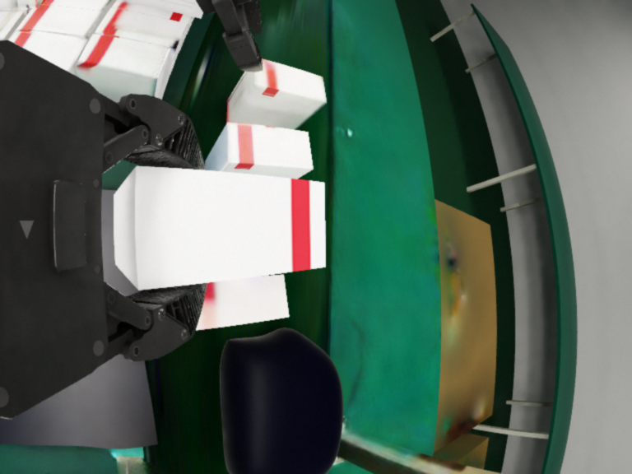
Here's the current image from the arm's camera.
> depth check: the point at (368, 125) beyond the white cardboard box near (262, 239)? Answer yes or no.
Yes.
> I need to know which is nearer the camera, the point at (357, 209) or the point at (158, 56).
The point at (158, 56).
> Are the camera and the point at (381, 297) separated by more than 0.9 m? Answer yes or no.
No.
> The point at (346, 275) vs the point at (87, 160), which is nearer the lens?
The point at (87, 160).
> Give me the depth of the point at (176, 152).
0.135 m.
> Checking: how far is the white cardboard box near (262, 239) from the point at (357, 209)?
0.490 m.
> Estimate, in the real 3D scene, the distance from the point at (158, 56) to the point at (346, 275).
0.506 m.
